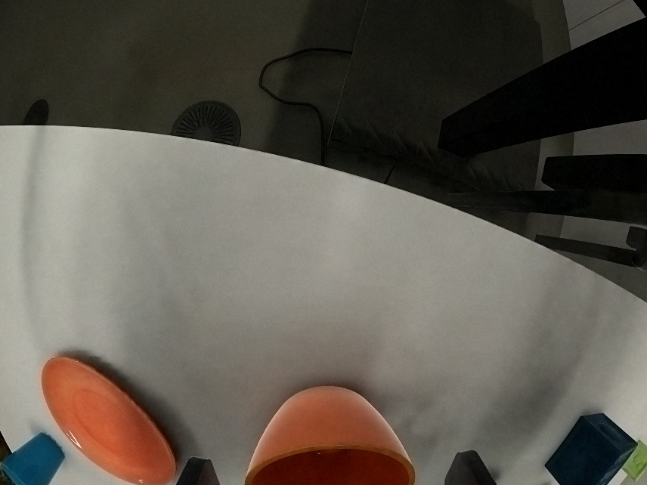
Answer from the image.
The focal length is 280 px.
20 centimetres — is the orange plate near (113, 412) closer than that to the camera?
yes
